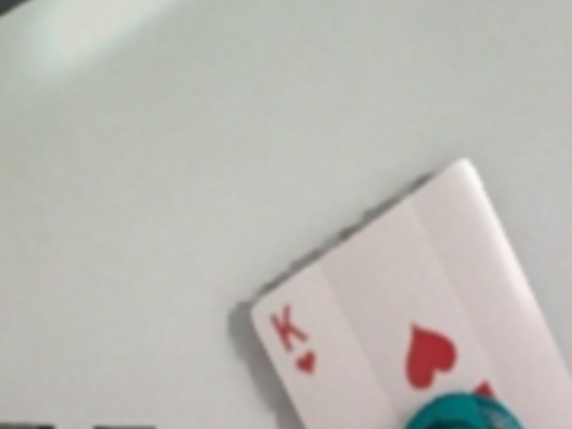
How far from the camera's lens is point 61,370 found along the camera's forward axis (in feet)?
0.754

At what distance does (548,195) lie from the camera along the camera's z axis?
28.5cm

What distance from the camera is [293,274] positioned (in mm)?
254

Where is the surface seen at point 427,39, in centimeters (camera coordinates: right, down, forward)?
(2.7, -3.3, 27.0)

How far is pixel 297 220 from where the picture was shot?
0.254 meters

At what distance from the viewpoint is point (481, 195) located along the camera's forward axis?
0.273 m

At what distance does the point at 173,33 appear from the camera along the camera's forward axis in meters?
0.242

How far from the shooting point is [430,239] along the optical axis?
0.870 ft

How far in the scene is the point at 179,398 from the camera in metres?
0.241

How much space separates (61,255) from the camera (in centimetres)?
23.0
